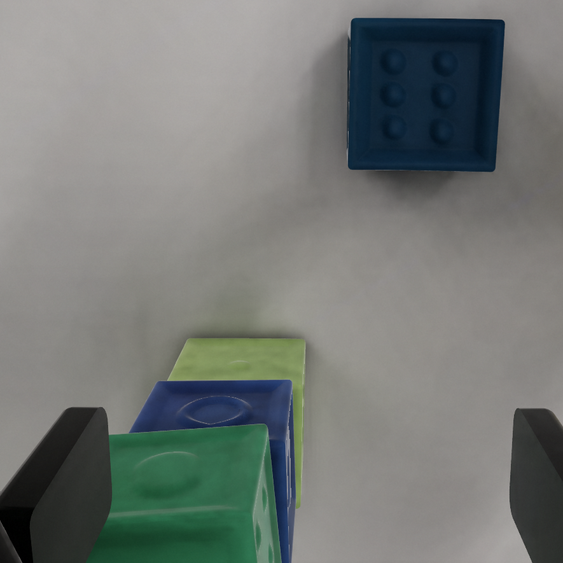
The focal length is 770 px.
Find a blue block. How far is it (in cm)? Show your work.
Position in the image: (423, 114)
Endpoints: (423, 170), (426, 17)
Size in pixels = sqrt((426 - 423)^2 + (170 - 17)^2) = 153 px
Physical size: about 5.3 cm
Distance from the camera = focal length * physical size / size in pixels = 770 * 5.3 / 153 = 26.7 cm
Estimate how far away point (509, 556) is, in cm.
37.8
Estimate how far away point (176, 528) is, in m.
0.193
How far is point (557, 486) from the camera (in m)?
0.118
